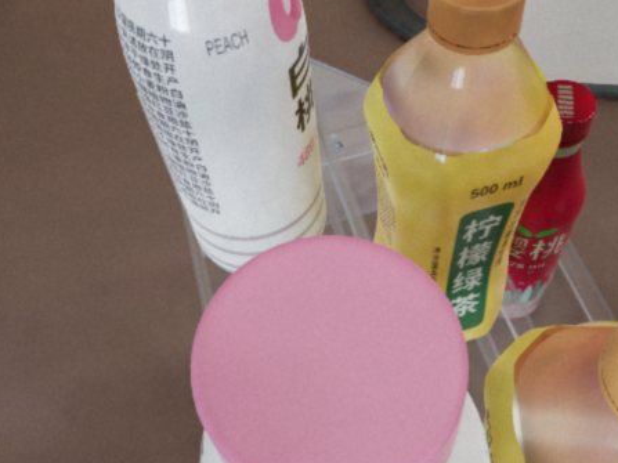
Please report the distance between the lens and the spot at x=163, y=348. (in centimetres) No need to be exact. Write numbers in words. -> Forty-eight centimetres.
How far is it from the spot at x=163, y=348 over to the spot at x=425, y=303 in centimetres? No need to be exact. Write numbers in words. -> Forty centimetres.
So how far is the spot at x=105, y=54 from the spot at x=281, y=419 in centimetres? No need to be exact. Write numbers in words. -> Sixty centimetres.
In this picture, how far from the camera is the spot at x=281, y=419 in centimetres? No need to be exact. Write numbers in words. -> Ten centimetres.
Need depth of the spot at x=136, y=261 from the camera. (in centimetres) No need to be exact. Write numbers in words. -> Fifty-two centimetres.
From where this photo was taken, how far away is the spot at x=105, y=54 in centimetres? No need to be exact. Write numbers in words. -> Sixty-three centimetres.
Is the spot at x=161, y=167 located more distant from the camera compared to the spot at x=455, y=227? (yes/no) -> Yes.
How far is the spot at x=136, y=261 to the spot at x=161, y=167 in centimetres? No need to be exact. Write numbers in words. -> Eight centimetres.
